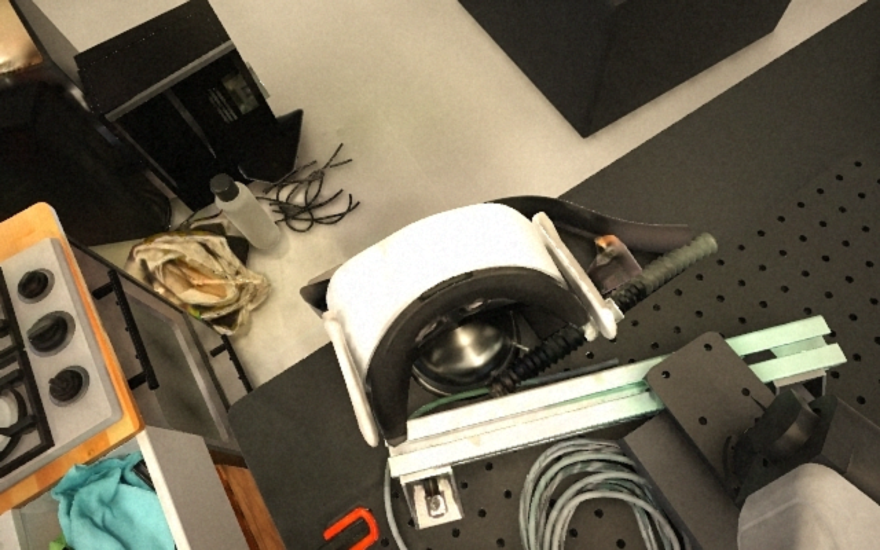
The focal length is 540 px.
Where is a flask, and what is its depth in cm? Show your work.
Pixel: (257, 227)
Edges: (232, 221), (256, 199)
Apparent size = √((256 - 232)² + (221 - 199)²) = 33 px
True size ≈ 7.5 cm
Depth = focal length · true size / apparent size = 540 · 7.5 / 33 = 122.7 cm
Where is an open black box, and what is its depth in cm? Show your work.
Pixel: (202, 90)
Edges: (134, 156), (243, 62)
Apparent size = √((243 - 134)² + (156 - 62)²) = 144 px
True size ≈ 32.6 cm
Depth = focal length · true size / apparent size = 540 · 32.6 / 144 = 122.2 cm
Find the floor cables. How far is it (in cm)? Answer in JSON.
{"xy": [267, 190], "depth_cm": 142.4}
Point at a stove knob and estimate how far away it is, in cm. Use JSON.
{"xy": [72, 385], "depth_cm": 63.7}
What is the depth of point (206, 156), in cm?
134.5
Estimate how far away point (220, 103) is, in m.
1.361
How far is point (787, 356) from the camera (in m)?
0.416
